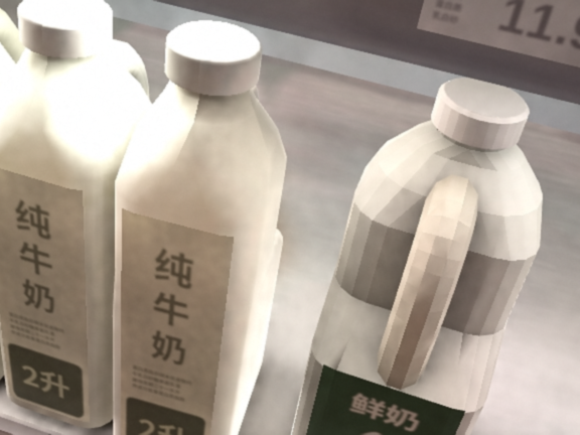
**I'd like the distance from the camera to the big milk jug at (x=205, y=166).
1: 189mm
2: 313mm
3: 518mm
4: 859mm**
2

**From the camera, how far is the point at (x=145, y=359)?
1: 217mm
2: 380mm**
2

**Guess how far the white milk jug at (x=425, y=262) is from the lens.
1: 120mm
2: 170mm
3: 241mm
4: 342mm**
4

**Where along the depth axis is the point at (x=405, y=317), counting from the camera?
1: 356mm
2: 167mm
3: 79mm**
1

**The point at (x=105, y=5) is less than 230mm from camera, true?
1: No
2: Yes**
1

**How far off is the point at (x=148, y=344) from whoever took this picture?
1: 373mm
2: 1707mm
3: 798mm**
1

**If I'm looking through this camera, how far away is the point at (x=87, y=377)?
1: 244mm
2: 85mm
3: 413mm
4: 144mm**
3

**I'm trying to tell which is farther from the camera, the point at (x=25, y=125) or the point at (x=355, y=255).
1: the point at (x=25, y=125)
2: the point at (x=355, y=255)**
2

